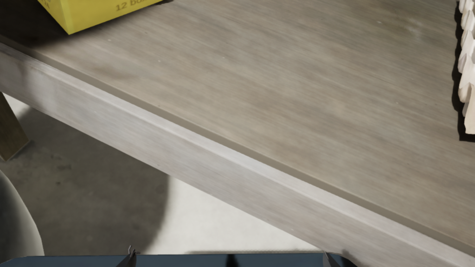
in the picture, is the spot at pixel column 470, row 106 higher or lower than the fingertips higher
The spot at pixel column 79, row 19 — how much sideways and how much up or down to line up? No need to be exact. 0.15 metres left, 0.10 metres up
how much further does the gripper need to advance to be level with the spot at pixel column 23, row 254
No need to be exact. 0.21 metres
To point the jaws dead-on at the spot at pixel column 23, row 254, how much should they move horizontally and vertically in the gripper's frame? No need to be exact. 0.26 metres left, 0.18 metres down
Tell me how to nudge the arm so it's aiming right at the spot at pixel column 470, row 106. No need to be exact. 0.21 metres right, 0.03 metres up
